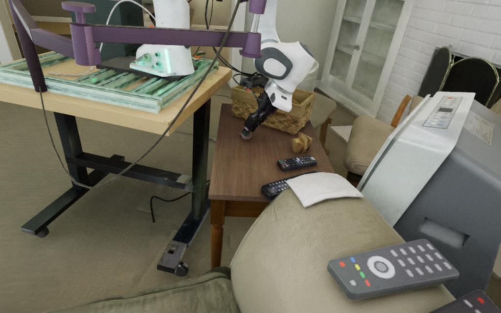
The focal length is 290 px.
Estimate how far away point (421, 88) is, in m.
2.206
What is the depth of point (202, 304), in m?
0.677
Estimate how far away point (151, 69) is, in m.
0.994
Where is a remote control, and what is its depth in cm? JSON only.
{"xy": [423, 261], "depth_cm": 45.8}
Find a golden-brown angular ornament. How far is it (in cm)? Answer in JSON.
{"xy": [298, 145], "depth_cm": 99.0}
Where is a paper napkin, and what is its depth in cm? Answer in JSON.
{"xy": [321, 187], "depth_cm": 63.3}
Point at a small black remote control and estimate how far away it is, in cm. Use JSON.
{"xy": [290, 162], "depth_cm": 92.8}
